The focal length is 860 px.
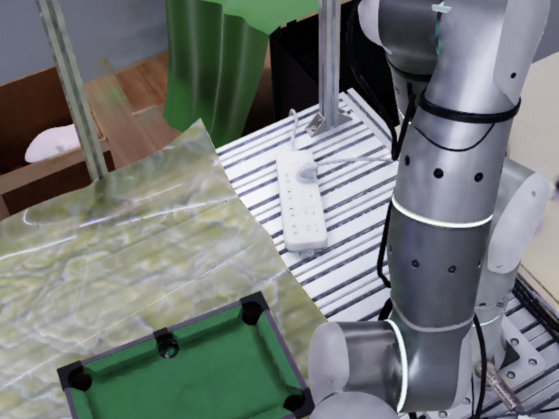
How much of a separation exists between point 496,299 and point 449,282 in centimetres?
40.9

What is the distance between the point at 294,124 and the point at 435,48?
3.249ft

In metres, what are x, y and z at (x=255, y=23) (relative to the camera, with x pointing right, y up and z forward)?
(-0.057, 0.451, 2.095)

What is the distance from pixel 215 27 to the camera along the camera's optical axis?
2.381 metres

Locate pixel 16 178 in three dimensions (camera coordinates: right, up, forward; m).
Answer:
(-0.698, 0.083, 2.294)

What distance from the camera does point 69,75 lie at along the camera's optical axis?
142.8cm

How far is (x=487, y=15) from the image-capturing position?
755mm

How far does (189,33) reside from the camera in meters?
2.625

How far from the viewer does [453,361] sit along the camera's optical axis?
0.896 m

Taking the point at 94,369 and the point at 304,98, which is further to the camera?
the point at 304,98

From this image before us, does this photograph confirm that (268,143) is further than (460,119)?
Yes

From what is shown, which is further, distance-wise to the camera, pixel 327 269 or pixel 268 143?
pixel 268 143

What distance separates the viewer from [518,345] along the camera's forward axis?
142.9 cm

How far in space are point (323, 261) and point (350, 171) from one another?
0.228 meters

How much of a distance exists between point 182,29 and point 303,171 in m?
1.168

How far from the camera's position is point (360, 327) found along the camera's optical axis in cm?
90.9

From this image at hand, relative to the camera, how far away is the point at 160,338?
1.407 meters

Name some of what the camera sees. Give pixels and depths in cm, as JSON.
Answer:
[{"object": "white power strip", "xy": [299, 223], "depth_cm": 159.2}]
